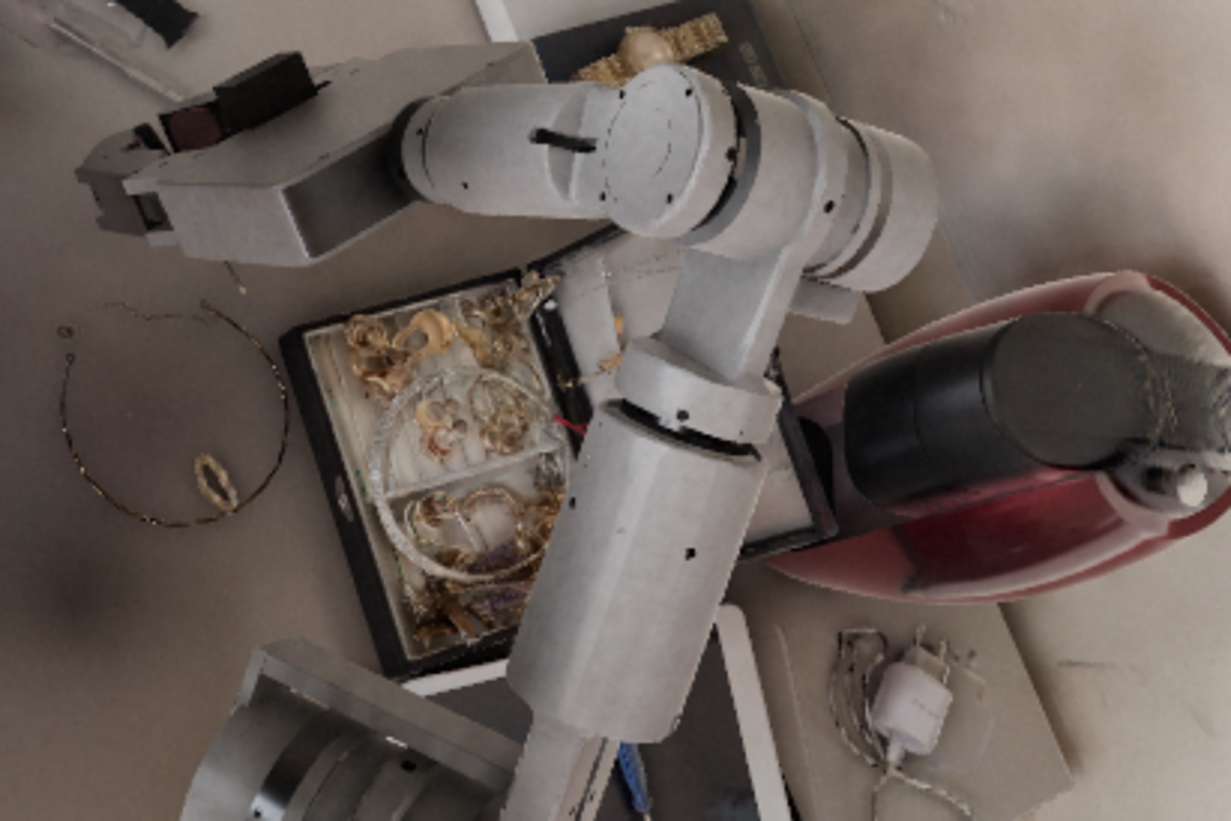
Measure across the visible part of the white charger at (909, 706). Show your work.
Actual size ~ 8.2 cm
Opposite edges: (885, 775), (929, 653)
Size in the image = sqrt((929 - 885)**2 + (775 - 653)**2) = 130 px
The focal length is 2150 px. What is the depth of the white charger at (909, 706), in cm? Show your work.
Depth = focal length * actual size / size in the image = 2150 * 8.2 / 130 = 135.6 cm
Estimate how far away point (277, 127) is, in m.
1.012
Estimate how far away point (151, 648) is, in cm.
116.2
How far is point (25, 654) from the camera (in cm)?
113.2
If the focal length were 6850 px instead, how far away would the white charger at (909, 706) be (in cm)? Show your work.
Depth = focal length * actual size / size in the image = 6850 * 8.2 / 130 = 432.1 cm
